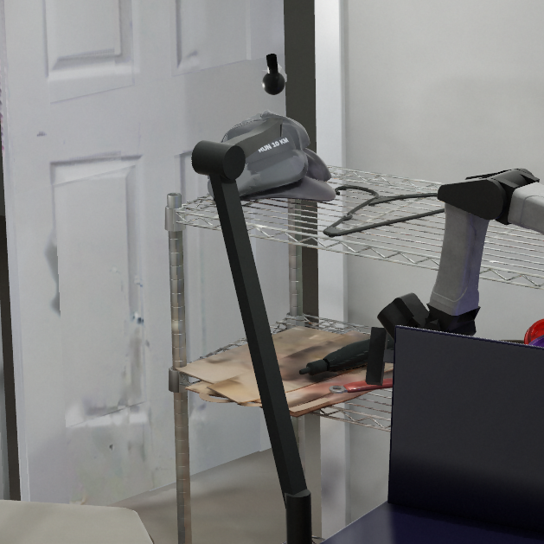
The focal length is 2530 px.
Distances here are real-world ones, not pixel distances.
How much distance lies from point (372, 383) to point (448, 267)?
0.275 meters

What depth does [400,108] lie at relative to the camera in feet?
15.875

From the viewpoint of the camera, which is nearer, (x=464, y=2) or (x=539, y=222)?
(x=539, y=222)

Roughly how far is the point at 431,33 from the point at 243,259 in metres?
1.335

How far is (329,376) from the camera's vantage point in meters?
4.472

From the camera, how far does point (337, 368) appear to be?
4.467 meters

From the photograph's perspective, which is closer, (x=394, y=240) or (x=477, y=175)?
(x=477, y=175)

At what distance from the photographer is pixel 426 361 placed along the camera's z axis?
3.429 meters

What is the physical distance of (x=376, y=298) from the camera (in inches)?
195.72

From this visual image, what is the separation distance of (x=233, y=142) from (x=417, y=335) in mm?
435

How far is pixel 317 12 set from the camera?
4.845 m

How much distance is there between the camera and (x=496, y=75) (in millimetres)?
4735

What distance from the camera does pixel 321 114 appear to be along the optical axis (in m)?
4.899

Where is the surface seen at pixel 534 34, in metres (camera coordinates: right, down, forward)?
(0.485, -0.440, 4.680)

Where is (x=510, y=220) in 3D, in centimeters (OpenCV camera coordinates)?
(35.7, -7.8, 378.4)

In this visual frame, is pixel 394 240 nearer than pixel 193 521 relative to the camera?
Yes

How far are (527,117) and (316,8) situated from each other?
460mm
